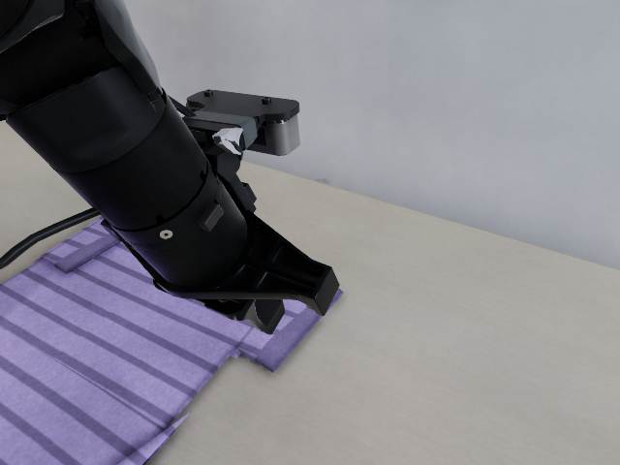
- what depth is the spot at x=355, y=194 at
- 61.9 cm
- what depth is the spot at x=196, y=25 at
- 60.5 cm
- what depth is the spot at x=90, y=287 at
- 44.8 cm
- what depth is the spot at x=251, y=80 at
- 61.0 cm
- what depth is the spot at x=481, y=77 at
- 47.9 cm
